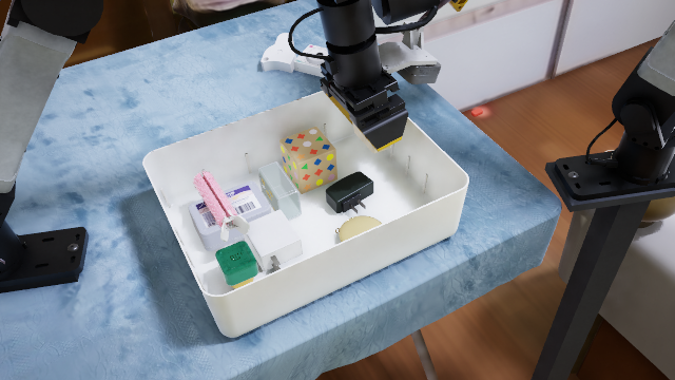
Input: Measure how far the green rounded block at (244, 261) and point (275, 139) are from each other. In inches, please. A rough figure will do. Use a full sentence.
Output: The distance of the green rounded block at (244, 261) from point (275, 139) is about 8 inches.
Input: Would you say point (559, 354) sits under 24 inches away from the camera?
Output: no
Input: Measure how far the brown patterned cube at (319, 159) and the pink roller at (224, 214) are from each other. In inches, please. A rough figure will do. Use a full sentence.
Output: In the real scene, the brown patterned cube at (319, 159) and the pink roller at (224, 214) are separated by 6 inches, point to point.
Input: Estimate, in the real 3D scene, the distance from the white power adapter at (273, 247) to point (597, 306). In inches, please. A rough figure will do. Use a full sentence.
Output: The distance from the white power adapter at (273, 247) to point (597, 306) is 23 inches.
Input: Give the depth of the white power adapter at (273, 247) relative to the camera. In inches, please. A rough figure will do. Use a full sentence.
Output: From where the picture was taken, the white power adapter at (273, 247) is about 27 inches away.
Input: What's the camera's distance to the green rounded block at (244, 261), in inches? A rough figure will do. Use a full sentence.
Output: The z-distance from the camera to the green rounded block at (244, 261) is 26 inches.
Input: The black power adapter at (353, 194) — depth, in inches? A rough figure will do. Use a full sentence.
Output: The depth of the black power adapter at (353, 194) is 30 inches.
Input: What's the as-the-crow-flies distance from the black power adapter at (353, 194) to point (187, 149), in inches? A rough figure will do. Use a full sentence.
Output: A straight line from the black power adapter at (353, 194) to point (187, 149) would be 9 inches long.
